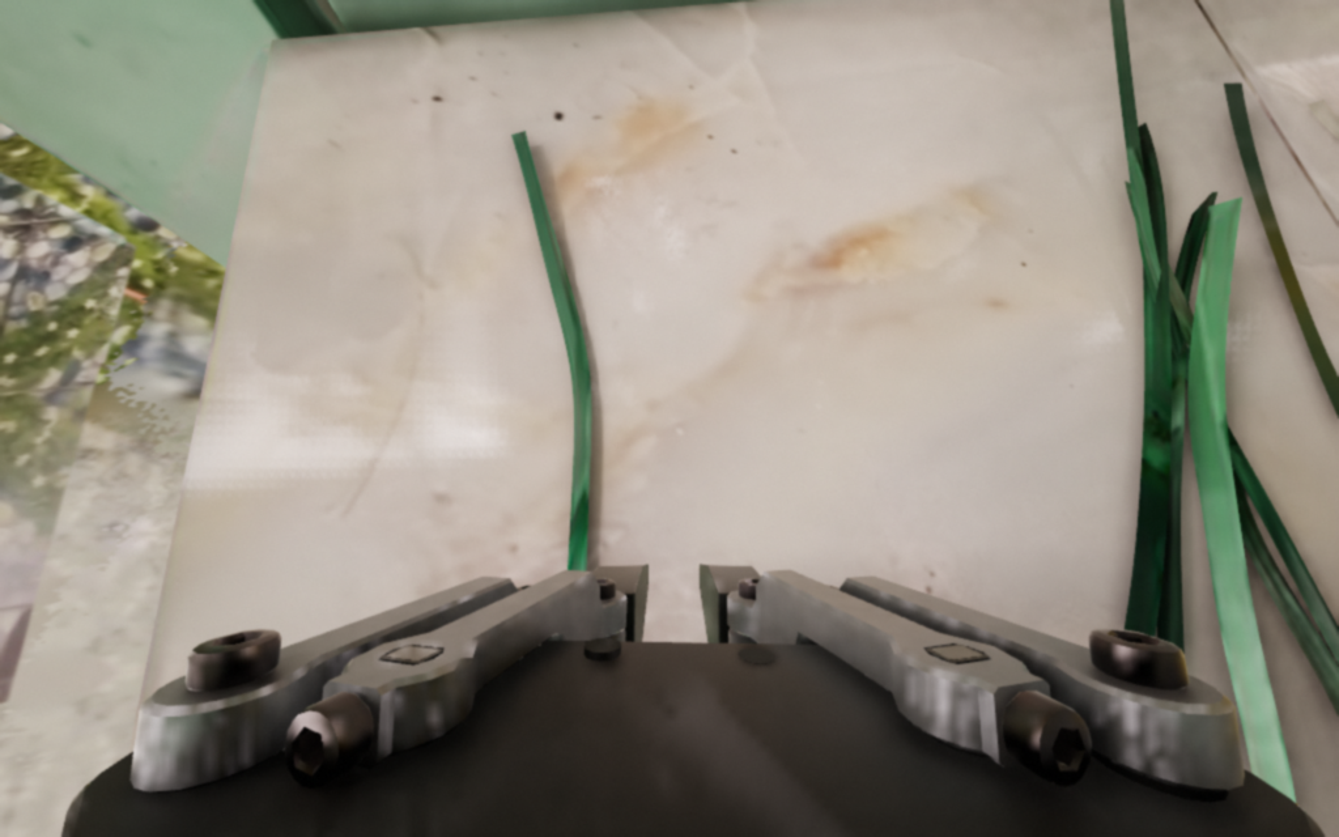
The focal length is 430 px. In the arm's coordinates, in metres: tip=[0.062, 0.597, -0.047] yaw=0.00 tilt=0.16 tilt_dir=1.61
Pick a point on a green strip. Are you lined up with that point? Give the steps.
Green strip: pixel (1249, 676)
Going straight down, the gripper lands at: (673, 567)
Error right in the image ≈ 0.219 m
Error up in the image ≈ -0.039 m
Image right, in the arm's axes = (cos(yaw), sin(yaw)) = (cos(0.00), sin(0.00)) = (1.000, 0.000)
Image up, in the arm's axes = (-sin(yaw), cos(yaw)) = (0.000, 1.000)
Move = error right × image right + error up × image up = 0.219 × (1.000, 0.000) + (-0.039) × (0.000, 1.000) = (0.219, -0.039) m
Target = tip + move = (0.062, 0.597) + (0.219, -0.039) = (0.281, 0.558) m
Length of the move = √(0.219² + (-0.039)²) = 0.222 m
Lined up (within 0.02 m)? 0.222 ≥ 0.02, so no
